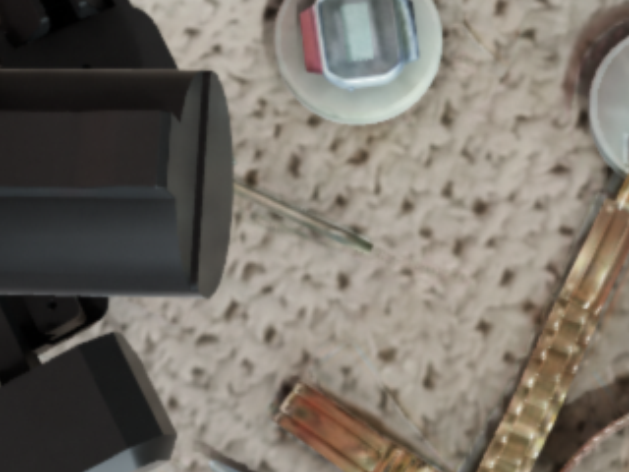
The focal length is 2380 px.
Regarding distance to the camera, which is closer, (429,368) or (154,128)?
(154,128)

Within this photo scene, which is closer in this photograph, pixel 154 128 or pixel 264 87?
pixel 154 128

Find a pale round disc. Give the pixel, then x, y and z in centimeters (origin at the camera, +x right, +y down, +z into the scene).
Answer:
[394,95], at (2.6, -4.7, 79.0)

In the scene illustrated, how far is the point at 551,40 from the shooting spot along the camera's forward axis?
0.80 m

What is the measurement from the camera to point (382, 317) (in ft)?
2.58

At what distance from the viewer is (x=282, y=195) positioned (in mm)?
794

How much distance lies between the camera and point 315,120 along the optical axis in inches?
31.44

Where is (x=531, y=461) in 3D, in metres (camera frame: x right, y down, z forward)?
(0.070, 0.072, 0.768)

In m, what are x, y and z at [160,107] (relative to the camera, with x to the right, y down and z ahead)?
(-0.037, -0.031, 0.572)

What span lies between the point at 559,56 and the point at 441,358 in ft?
0.36

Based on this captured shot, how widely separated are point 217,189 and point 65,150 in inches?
2.08

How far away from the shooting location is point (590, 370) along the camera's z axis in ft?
2.56

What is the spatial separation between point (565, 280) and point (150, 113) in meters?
0.26

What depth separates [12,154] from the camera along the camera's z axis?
564mm

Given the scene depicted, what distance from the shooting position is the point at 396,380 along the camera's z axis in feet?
2.56

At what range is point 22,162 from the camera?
1.846 feet
